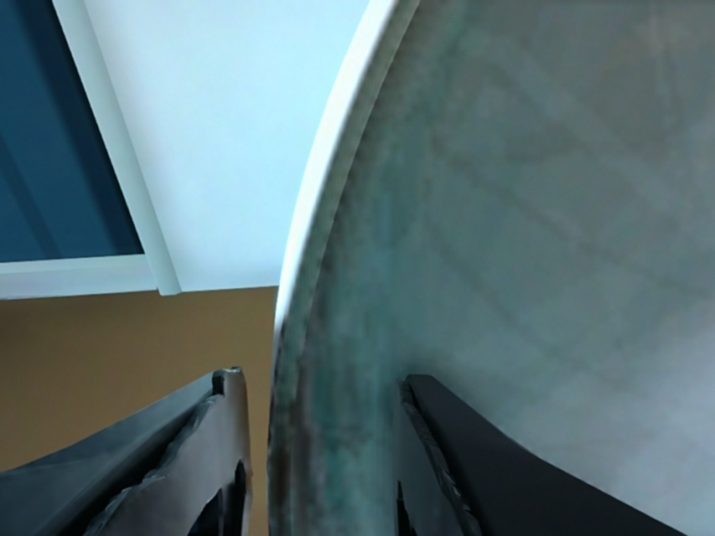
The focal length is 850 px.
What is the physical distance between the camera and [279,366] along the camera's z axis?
0.229 ft

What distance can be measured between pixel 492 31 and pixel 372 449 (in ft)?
0.166

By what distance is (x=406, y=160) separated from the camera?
90mm

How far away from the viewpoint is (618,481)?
0.415ft

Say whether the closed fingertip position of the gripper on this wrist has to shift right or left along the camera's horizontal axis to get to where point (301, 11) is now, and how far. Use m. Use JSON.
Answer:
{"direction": "left", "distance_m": 0.034}

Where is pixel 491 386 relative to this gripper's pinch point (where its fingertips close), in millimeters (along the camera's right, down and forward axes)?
(21, -3, 8)

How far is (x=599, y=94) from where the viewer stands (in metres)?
0.097

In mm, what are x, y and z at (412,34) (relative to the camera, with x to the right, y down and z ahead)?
(6, -23, 85)

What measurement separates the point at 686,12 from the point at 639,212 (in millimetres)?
24

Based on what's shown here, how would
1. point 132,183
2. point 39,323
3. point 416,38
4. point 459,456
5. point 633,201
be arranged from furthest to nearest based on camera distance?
point 39,323
point 132,183
point 633,201
point 416,38
point 459,456

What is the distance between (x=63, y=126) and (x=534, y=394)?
0.656m

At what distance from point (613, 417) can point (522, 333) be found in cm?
2.5

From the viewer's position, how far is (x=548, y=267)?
104mm

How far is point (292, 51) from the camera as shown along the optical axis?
609mm

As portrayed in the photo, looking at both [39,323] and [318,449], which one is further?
[39,323]

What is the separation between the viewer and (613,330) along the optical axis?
0.372 ft

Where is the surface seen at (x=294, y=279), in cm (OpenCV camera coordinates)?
(-0.5, 0.1, 6.8)

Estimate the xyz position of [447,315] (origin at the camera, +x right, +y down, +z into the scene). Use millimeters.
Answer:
(11, 6, 100)

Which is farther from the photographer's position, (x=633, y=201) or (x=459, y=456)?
(x=633, y=201)

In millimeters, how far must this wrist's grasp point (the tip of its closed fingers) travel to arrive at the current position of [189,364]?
708

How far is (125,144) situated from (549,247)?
61.0 centimetres

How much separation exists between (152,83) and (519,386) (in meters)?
0.563

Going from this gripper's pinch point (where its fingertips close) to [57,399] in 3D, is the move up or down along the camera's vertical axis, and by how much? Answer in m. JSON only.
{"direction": "down", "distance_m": 0.100}

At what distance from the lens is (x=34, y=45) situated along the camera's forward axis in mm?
632

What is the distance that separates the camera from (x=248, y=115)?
65.5 centimetres

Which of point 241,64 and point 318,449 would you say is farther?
point 241,64

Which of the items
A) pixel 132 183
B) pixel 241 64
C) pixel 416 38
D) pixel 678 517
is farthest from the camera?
pixel 132 183
